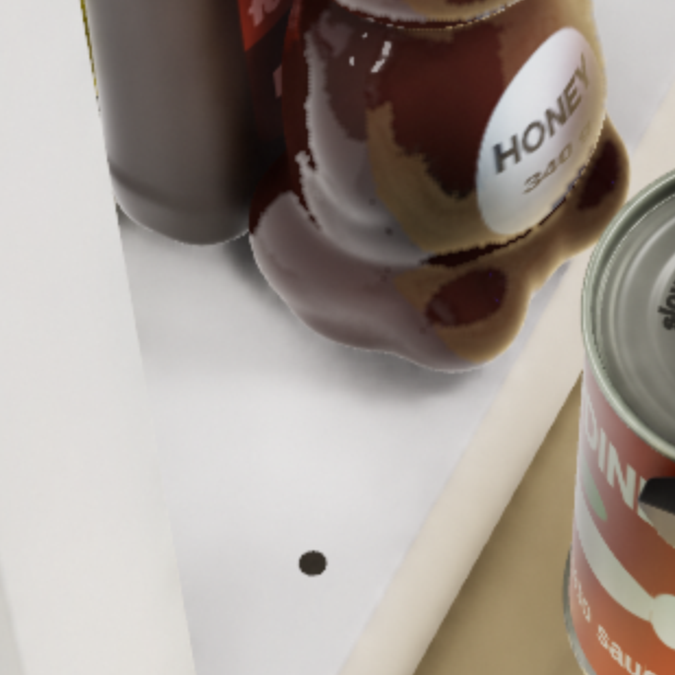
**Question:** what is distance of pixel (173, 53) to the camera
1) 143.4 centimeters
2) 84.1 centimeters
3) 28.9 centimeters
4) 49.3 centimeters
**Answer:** 2

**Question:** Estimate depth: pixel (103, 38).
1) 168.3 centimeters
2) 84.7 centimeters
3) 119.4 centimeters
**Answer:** 2

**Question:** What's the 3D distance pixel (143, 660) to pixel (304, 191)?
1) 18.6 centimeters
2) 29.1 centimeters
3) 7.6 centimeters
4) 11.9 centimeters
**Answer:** 4

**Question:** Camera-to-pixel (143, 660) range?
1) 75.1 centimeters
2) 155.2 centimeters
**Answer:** 1

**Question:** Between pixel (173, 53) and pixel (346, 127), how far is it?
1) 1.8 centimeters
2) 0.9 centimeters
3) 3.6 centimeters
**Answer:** 3

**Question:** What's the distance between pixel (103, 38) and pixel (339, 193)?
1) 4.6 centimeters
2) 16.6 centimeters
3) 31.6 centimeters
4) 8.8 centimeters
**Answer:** 1

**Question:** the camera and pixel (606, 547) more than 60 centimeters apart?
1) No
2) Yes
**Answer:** 2

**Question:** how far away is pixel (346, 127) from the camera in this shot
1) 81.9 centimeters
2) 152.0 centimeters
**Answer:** 1

